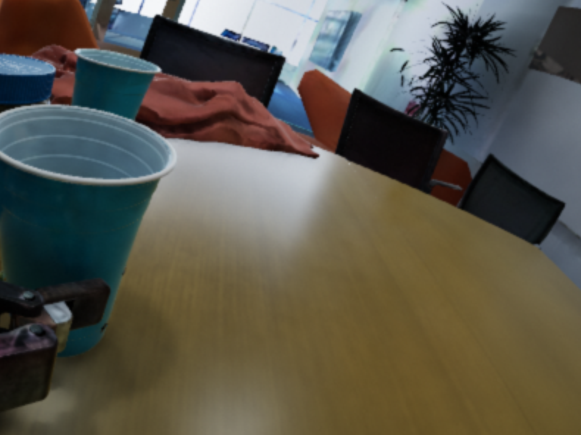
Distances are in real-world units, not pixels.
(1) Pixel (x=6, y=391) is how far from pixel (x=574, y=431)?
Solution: 48.4 cm
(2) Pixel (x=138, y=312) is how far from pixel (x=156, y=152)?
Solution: 11.3 cm
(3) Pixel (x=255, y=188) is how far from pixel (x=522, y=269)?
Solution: 63.8 cm
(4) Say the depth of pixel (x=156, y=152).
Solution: 20.5 cm
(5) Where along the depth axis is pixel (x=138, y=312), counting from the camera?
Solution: 25.3 cm
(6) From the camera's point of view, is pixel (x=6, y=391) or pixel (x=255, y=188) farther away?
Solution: pixel (x=255, y=188)
